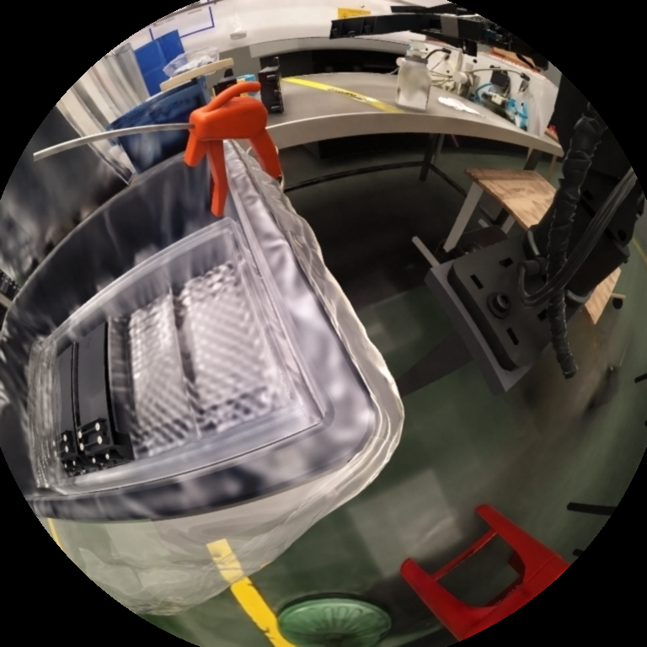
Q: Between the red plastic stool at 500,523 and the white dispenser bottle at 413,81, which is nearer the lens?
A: The white dispenser bottle, by the look of it.
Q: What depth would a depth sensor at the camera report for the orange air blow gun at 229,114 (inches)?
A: Approximately 4.2in.
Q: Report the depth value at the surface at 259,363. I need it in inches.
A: The depth is 10.0in.
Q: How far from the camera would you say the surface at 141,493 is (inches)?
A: It's 2.8in away.
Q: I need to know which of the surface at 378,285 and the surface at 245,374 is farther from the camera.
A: The surface at 378,285 lies farther out.
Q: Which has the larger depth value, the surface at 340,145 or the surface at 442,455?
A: The farther one is the surface at 340,145.
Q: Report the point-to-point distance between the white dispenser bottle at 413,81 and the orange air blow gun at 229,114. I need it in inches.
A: 14.4in
